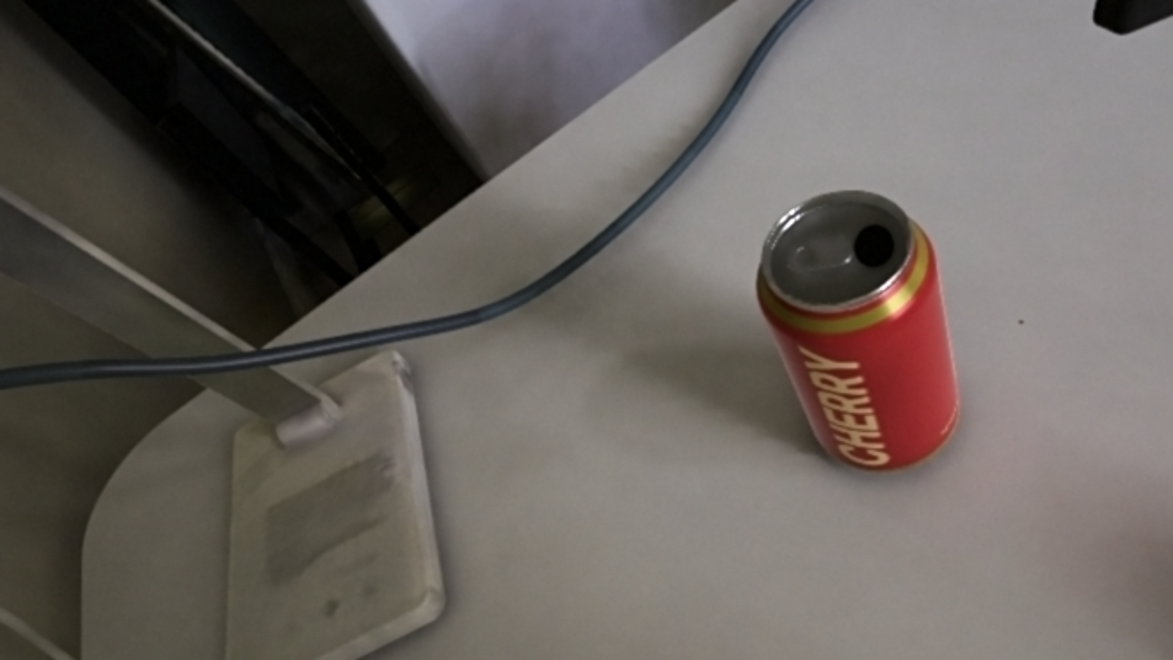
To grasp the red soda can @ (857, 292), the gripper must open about 61 mm.
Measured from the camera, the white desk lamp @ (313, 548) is 449 mm away.
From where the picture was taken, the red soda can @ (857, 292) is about 291 mm away.
